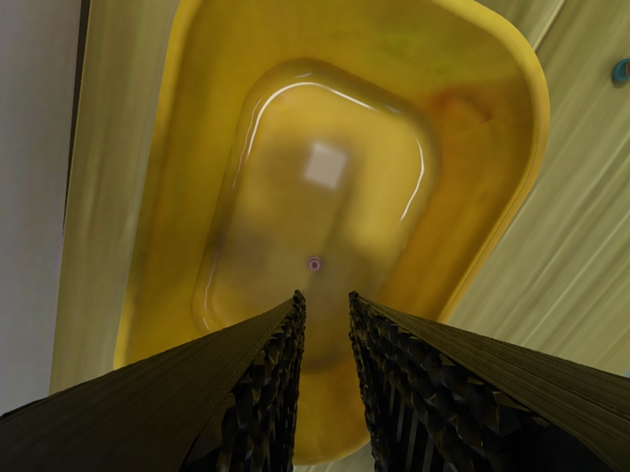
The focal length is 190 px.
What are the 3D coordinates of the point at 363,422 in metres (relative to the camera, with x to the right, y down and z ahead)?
(0.027, 0.104, 0.107)

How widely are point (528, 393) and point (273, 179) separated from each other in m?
0.129

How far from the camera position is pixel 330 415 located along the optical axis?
0.124 metres

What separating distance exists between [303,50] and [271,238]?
107mm

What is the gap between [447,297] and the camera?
85mm

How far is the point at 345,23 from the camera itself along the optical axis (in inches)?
3.07

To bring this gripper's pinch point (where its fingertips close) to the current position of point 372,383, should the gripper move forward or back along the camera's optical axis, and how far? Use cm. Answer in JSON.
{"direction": "back", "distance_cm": 2.9}

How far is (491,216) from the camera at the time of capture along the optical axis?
7.9 centimetres

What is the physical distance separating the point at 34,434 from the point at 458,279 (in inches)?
4.26

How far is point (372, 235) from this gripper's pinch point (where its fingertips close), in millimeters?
68

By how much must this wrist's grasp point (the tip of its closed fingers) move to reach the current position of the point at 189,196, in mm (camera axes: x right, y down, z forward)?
(-65, -52, 3)

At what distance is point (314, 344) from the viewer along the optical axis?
15.8 centimetres

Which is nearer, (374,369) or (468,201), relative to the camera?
(374,369)

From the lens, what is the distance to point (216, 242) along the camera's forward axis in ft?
0.443

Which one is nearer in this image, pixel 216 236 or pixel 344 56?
pixel 344 56

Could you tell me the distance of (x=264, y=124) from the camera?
4.68 inches

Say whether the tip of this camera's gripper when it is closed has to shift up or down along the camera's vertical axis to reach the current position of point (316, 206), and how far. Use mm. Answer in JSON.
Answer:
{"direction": "up", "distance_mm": 53}

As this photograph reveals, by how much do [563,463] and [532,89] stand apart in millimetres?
100

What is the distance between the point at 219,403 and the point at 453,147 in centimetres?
13.9

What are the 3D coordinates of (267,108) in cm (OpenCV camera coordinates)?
(-2.9, -7.7, 11.7)

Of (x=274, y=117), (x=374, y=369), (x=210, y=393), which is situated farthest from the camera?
(x=274, y=117)

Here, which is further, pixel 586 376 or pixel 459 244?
pixel 459 244

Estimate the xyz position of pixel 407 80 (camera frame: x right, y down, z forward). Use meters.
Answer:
(0.046, -0.077, 0.095)

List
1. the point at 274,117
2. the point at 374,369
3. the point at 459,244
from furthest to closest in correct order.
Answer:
the point at 274,117, the point at 459,244, the point at 374,369

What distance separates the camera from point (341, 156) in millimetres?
124

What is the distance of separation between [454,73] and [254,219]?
12.6 cm

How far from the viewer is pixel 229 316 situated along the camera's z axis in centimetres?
15.1
